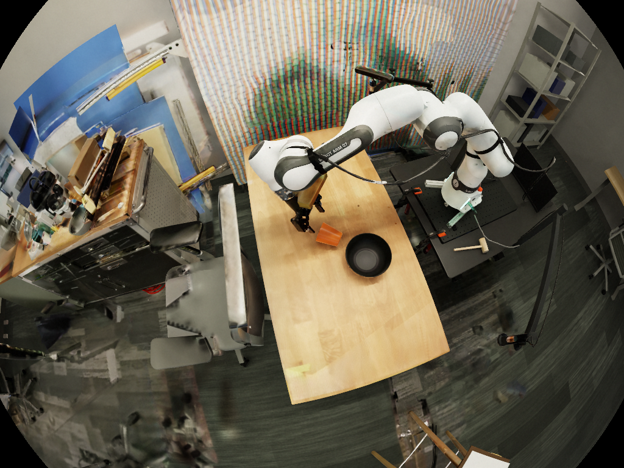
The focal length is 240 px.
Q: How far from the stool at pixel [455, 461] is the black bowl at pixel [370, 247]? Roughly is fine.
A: They're about 105 centimetres apart.
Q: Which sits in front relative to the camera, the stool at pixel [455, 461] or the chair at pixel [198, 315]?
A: Looks like the stool.
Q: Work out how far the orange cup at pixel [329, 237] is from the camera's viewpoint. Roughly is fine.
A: The orange cup at pixel [329, 237] sits about 89 centimetres away.
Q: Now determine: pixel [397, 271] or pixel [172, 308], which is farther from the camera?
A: Pixel [172, 308] is more distant.
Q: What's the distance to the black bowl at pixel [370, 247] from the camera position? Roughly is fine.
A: Roughly 92 centimetres from the viewpoint.
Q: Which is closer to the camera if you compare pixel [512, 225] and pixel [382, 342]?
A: The closer one is pixel [382, 342].
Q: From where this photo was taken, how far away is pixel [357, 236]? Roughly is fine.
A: Looks like 89 centimetres.
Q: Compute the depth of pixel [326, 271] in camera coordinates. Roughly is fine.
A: Roughly 90 centimetres from the viewpoint.
